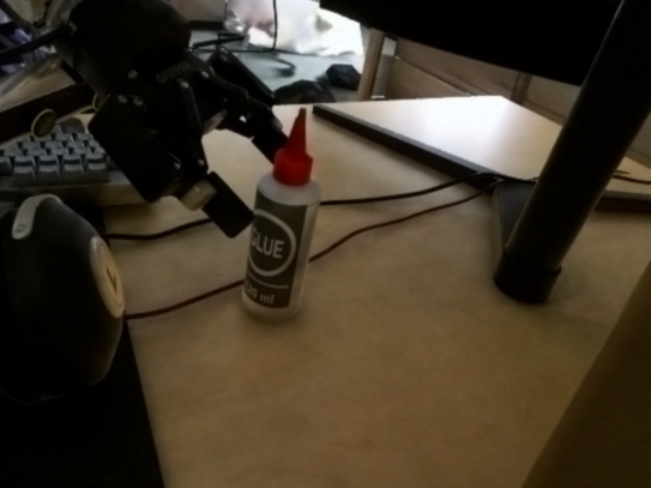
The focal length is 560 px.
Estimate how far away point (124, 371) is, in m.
0.33
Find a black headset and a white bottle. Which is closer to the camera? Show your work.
Black headset: at (70, 294), depth ≈ 26.8 cm
White bottle: at (283, 211), depth ≈ 34.2 cm
Depths: 26.8 < 34.2
Answer: black headset
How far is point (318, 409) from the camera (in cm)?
32.6
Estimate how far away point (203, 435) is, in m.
0.30
